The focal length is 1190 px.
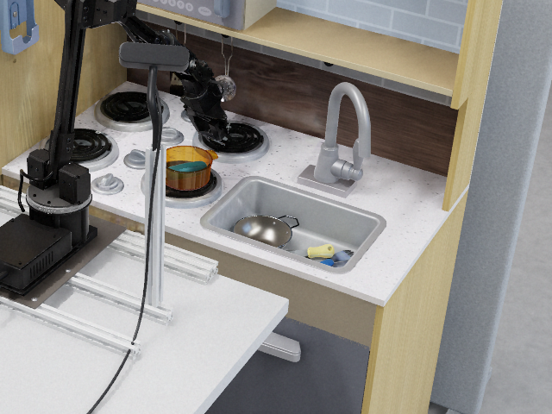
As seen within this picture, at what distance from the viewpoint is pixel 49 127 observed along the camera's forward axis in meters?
2.06

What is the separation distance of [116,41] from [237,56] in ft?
0.78

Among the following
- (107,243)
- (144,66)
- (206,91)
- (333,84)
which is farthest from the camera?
(333,84)

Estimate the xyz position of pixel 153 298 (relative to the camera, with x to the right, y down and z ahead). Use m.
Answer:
(-0.170, 0.127, 1.646)

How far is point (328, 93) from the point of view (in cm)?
207.2

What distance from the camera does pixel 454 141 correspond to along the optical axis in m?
1.88

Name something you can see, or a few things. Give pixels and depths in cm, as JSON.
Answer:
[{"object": "knife", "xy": [319, 250], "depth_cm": 191.9}, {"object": "stove knob", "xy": [109, 178], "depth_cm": 193.4}, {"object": "silver skimmer ladle", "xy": [226, 99], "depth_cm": 209.8}, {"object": "tap spout", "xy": [333, 106], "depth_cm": 190.6}]

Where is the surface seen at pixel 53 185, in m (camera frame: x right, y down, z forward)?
(-0.324, -0.032, 1.737)

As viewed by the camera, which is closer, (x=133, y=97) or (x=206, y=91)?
(x=206, y=91)

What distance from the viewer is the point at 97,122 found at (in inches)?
83.38

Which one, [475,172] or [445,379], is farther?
[445,379]

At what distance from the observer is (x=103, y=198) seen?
75.23 inches

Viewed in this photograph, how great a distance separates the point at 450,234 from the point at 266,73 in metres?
0.43

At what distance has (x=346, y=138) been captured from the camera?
209.9 centimetres

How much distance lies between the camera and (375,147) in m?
2.08

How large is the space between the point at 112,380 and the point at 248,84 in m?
0.77

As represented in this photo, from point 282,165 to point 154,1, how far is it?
1.146 ft

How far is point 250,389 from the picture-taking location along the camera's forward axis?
195.0 cm
